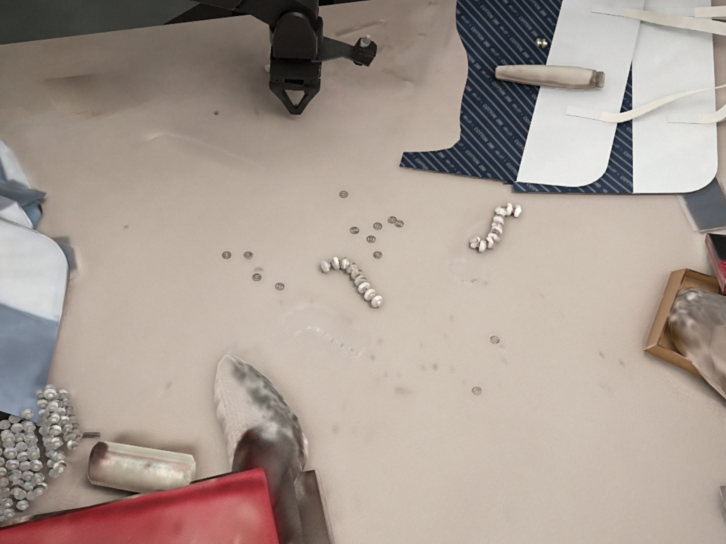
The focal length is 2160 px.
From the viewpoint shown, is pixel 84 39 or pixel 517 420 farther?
pixel 84 39

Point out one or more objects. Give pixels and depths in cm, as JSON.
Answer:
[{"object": "cream cylinder", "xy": [120, 468], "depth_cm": 252.5}]

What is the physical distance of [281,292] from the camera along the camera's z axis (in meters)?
2.747

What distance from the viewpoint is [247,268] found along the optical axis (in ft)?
9.093

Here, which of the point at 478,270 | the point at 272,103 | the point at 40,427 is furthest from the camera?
the point at 272,103

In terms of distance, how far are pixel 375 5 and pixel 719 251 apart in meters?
0.648

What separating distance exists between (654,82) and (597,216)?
0.842 feet

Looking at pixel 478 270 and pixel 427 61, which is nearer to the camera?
pixel 478 270

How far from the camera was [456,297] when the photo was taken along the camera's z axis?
2.749 meters

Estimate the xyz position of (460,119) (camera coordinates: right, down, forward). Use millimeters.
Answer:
(133, -208, 2944)

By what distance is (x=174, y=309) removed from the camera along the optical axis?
8.946 feet

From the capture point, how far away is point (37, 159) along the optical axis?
9.455ft

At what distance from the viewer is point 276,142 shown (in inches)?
114.59

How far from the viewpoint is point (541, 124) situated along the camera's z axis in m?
2.930

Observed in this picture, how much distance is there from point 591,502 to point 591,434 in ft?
0.322

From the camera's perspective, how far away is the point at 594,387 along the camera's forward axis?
2.664 metres

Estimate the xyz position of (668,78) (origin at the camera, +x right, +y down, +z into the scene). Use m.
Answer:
(0.423, -0.268, 2.989)

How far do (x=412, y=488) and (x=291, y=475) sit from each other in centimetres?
14.7
